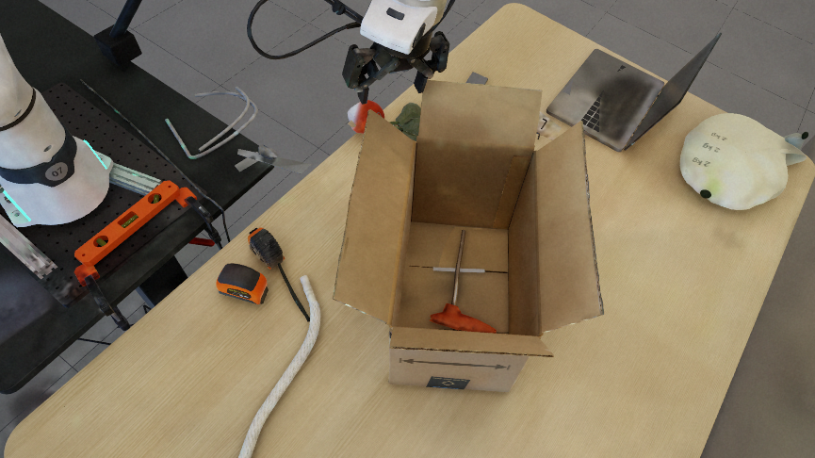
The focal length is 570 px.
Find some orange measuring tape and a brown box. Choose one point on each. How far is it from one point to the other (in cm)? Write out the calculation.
Orange measuring tape: at (229, 278), depth: about 96.7 cm
Brown box: at (521, 251), depth: about 98.3 cm
Gap in the image plane: about 50.2 cm
Depth gap = 98.3 - 96.7 = 1.6 cm
Straight-line distance = sqrt(gap in the image plane^2 + depth gap^2) = sqrt(50.2^2 + 1.6^2) = 50.2 cm
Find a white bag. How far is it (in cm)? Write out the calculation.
Location: (728, 162)
Edges: (682, 147), (787, 175)
Size in the image = sqrt((787 - 682)^2 + (175 - 147)^2) = 109 px
Physical size: about 23.6 cm
Depth = focal length * physical size / size in the image = 570 * 23.6 / 109 = 123.4 cm
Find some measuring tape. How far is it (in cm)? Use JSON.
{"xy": [268, 253], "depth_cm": 102.4}
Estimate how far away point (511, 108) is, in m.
0.94
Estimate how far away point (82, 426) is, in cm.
88.5
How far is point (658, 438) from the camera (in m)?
0.97
